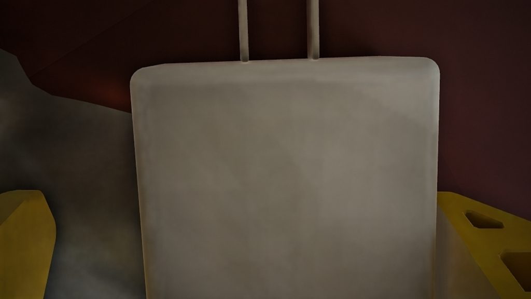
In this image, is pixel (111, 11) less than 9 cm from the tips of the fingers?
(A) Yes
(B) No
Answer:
A
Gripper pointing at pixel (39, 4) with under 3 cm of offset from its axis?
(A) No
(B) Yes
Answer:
A
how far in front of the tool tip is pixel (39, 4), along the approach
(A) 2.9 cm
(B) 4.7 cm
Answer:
A
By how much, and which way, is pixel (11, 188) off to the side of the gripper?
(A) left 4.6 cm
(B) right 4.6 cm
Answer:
A
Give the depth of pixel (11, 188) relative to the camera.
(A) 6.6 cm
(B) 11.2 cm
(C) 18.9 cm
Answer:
B
